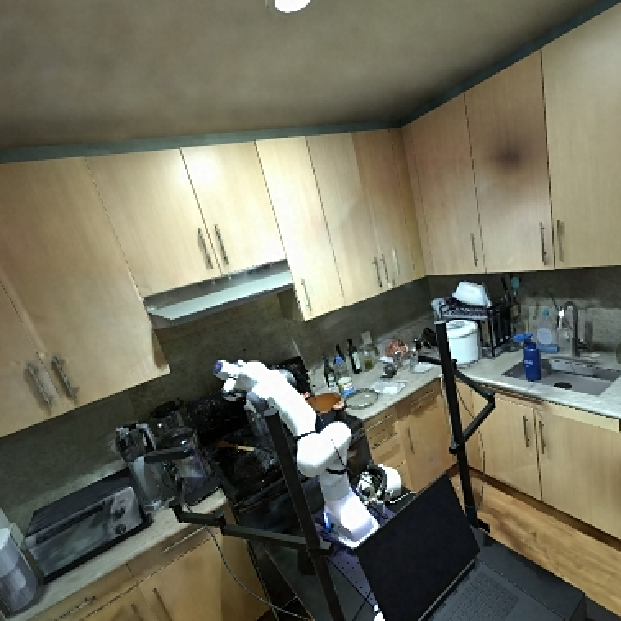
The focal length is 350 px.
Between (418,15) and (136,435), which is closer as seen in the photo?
(418,15)

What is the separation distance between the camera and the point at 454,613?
2.719 feet

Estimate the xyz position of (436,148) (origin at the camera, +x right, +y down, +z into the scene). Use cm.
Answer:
(77.7, -97.4, 217.0)

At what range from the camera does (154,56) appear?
4.181 feet

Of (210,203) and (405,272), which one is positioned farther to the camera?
(405,272)

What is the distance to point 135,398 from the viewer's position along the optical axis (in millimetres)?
1940

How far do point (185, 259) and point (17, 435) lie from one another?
1.16m

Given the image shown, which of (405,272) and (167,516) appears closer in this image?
(167,516)

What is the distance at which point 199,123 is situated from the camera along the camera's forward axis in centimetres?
191.5

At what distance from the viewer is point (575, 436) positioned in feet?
5.22

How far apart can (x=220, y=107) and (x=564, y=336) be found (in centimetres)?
234.9

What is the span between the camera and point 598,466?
1531 millimetres

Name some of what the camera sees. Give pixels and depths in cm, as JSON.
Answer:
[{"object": "toaster oven", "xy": [104, 515], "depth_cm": 147.7}, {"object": "cabinet door", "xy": [228, 169], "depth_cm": 184.7}]

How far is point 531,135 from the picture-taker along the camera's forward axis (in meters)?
1.70

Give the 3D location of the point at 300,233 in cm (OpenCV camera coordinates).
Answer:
(-5.0, -42.6, 204.6)

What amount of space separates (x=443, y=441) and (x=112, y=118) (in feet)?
8.46

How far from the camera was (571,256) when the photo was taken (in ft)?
5.50

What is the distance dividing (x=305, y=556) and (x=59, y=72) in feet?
6.11
